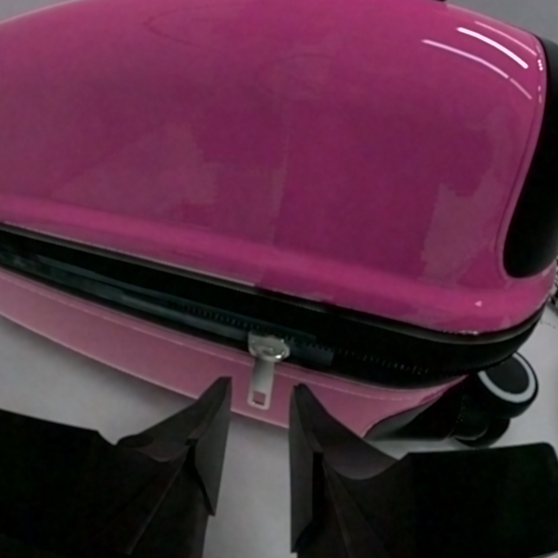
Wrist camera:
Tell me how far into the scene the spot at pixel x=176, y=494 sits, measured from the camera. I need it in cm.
~6.5 centimetres
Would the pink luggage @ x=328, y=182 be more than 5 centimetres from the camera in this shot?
yes
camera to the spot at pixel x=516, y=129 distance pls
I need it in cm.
~7.1 centimetres
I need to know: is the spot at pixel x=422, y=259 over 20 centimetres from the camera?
no
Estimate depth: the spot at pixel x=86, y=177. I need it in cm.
~11.4 centimetres
